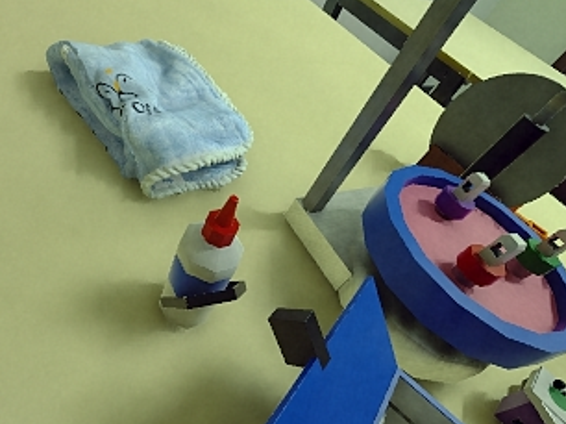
open gripper how much for the blue folded towel?
Answer: about 11.2 cm
Roughly how long would you say the blue folded towel is?
Answer: about 16.1 cm
Give me the depth of the red octagonal block at (483,271).
Answer: about 20.9 cm
